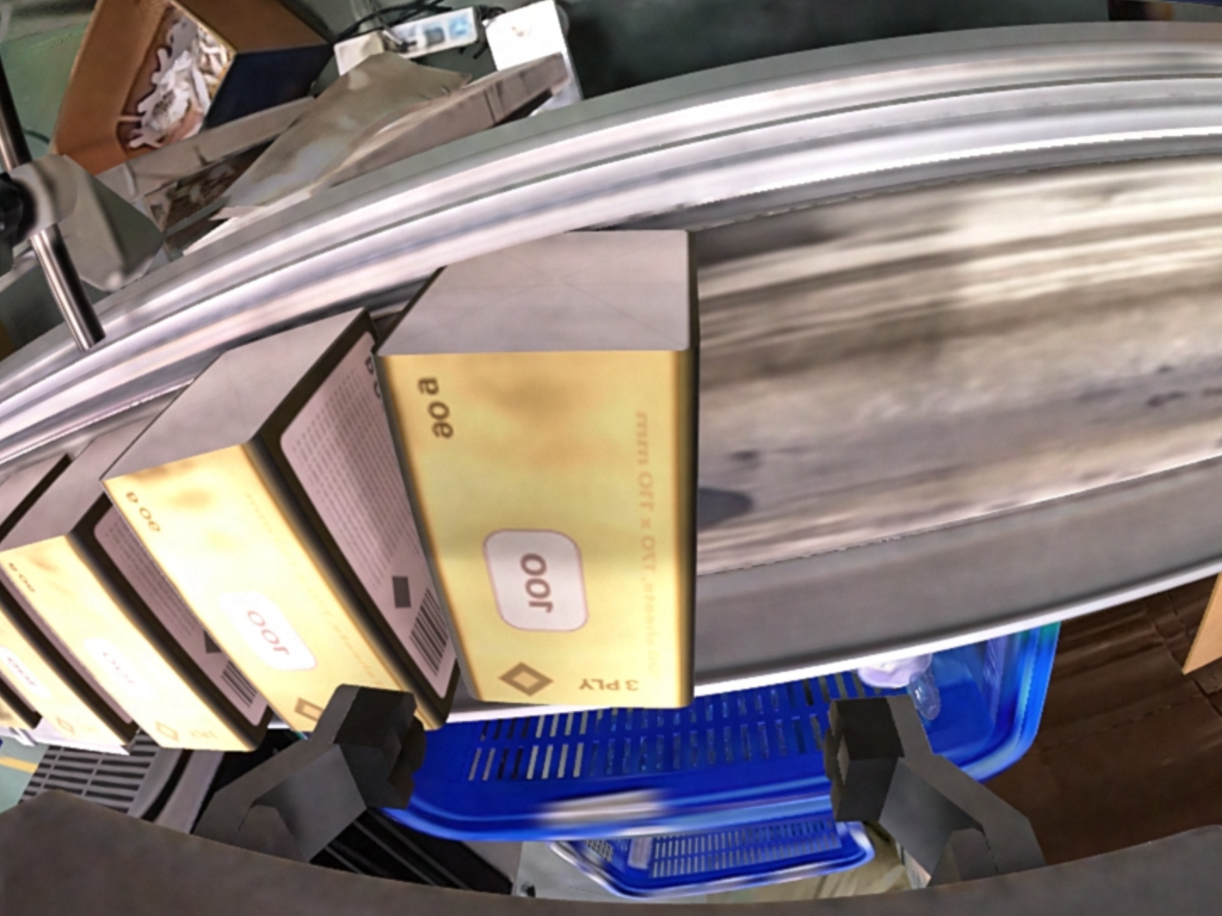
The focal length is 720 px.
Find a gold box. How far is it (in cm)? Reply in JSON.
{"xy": [582, 366], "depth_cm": 14.0}
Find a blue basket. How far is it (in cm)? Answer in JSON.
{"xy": [491, 811], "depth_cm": 73.2}
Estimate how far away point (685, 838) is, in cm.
177.7
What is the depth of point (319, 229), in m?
0.203
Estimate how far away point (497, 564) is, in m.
0.171
